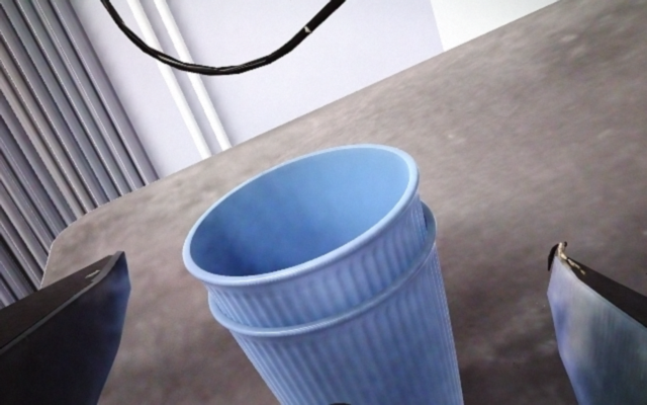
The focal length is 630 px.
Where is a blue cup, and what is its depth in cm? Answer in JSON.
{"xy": [320, 251], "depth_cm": 25.7}
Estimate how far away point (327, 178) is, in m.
0.246
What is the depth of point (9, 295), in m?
1.349
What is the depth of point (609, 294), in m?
0.111
